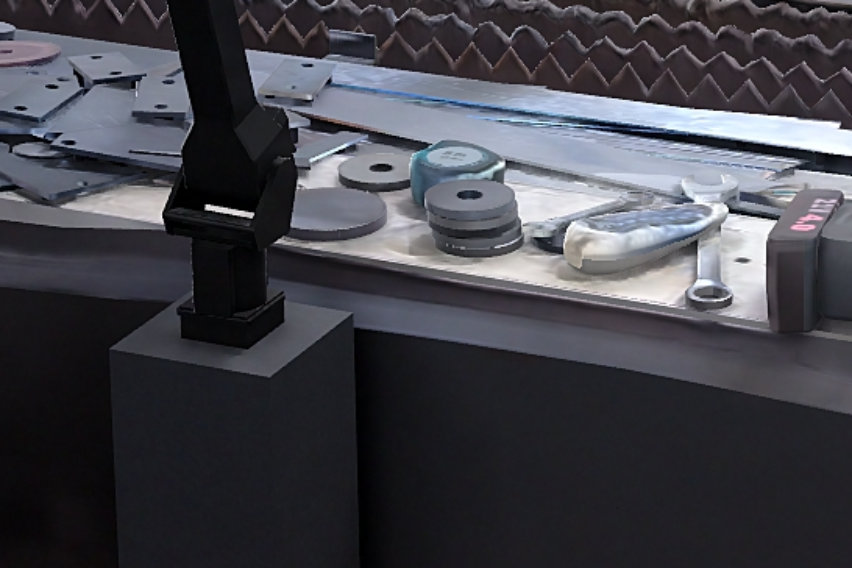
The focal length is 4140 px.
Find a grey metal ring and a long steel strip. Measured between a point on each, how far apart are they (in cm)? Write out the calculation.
Grey metal ring: at (445, 198), depth ≈ 337.4 cm
Long steel strip: at (805, 134), depth ≈ 364.5 cm
Gap in the image plane ≈ 31.9 cm
Depth gap = 364.5 − 337.4 = 27.1 cm
Distance = √(gap in the image plane² + depth gap²) = √(31.9² + 27.1²) = 41.9 cm
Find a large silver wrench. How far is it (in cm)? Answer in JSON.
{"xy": [710, 269], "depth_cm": 330.1}
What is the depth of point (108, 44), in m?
3.97
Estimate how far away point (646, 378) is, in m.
3.22
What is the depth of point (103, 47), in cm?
395.8
